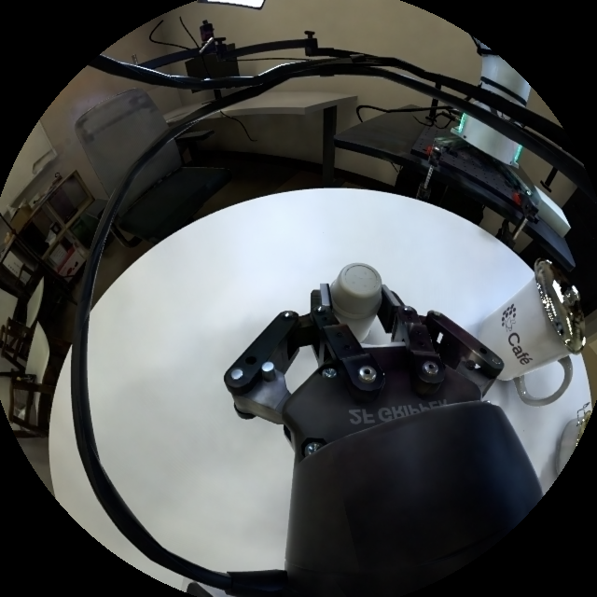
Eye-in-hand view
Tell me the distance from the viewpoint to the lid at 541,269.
roughly 9.7 cm
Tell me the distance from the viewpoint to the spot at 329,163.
roughly 120.3 cm
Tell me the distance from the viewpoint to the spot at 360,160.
roughly 137.3 cm
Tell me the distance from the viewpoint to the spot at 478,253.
roughly 23.7 cm
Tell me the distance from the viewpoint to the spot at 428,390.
roughly 6.4 cm
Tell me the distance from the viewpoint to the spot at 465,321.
roughly 18.9 cm
